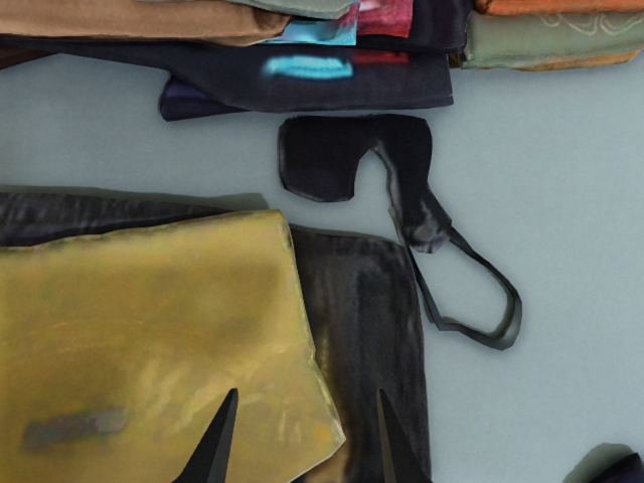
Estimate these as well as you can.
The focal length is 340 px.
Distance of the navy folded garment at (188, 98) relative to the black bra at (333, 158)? 4.1 in
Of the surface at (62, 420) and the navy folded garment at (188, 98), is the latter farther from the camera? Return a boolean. true
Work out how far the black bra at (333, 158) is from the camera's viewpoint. 8.9 in
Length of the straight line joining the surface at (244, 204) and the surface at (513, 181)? 7.2 in
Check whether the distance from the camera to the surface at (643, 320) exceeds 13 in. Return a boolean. false
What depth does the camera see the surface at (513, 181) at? 9.1 in
